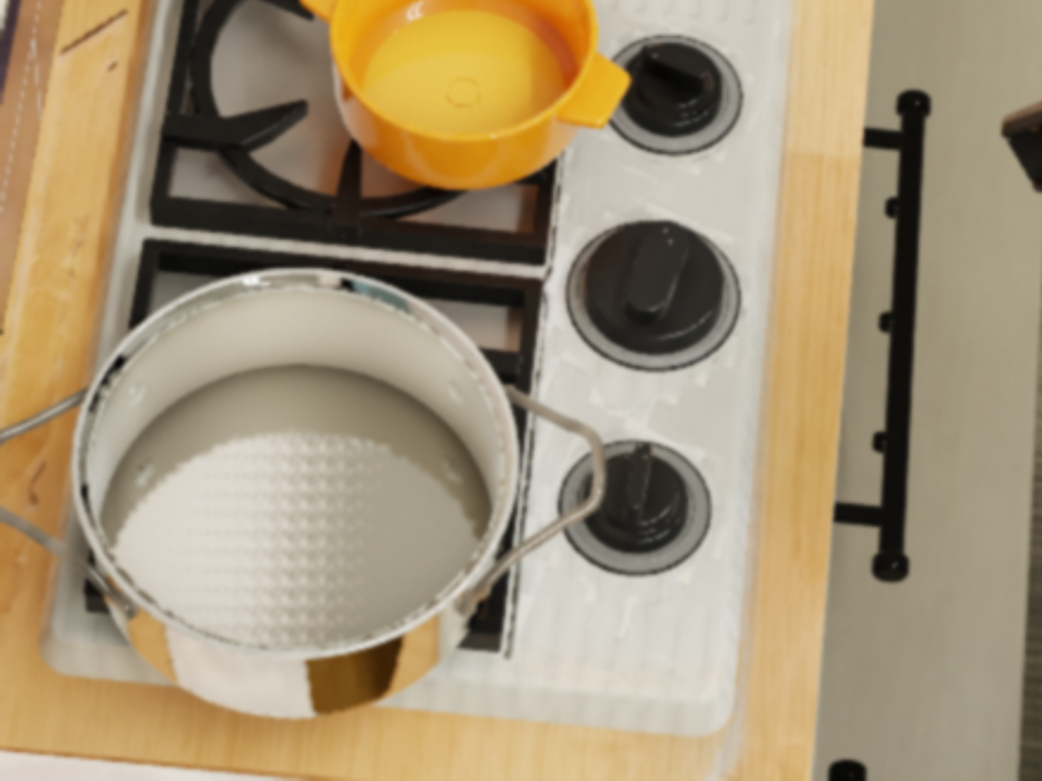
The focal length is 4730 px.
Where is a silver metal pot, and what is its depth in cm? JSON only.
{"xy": [297, 409], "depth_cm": 157.0}
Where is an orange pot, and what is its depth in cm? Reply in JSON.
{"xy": [435, 79], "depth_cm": 164.8}
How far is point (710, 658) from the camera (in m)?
1.565
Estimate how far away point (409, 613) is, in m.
1.535
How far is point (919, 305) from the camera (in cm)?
176.4
